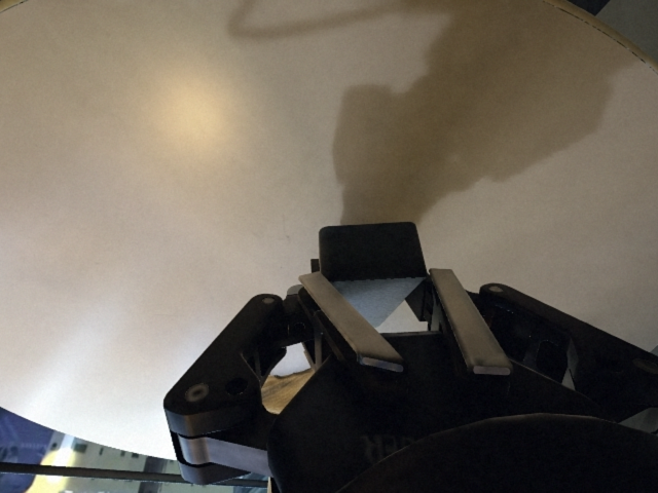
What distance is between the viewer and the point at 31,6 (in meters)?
0.125

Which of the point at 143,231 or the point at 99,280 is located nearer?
the point at 143,231

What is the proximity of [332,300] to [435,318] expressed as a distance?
4.4 centimetres

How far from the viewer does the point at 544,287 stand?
285 mm

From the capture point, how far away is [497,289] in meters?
0.123

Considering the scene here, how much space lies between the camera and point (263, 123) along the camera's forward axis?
16.6 centimetres

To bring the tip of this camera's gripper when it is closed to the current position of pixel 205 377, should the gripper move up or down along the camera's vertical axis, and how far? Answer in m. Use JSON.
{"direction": "down", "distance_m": 0.021}

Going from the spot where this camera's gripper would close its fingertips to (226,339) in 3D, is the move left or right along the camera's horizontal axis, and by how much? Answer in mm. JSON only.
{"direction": "left", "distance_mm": 52}

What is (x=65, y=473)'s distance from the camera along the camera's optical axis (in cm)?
119.9

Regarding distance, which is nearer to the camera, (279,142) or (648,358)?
(648,358)

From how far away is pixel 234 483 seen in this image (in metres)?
1.494

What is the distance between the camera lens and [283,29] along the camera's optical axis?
13.8cm

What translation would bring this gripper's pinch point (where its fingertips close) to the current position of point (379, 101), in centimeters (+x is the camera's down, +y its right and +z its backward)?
(-9.8, 1.1, 1.0)

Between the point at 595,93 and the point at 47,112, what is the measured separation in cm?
31.2

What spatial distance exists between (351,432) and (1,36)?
22.8 centimetres

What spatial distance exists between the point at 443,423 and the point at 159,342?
1.093 ft

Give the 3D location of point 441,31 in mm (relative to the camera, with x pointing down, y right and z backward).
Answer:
(-108, 56, -144)

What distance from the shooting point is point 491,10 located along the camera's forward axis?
0.140 meters

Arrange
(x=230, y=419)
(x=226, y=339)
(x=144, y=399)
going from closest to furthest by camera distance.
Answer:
(x=230, y=419)
(x=226, y=339)
(x=144, y=399)

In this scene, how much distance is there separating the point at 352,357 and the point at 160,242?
0.202m

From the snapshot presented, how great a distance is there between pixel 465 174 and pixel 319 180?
0.100 meters

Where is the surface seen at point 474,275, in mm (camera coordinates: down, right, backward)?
(27, 133, -267)

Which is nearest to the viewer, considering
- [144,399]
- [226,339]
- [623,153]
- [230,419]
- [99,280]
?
[230,419]

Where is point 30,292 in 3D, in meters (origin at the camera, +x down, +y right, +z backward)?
(0.041, -0.271, -0.246)

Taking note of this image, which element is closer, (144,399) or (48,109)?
(48,109)

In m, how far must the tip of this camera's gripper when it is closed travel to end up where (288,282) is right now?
0.104

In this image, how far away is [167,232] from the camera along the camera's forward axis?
0.213 m
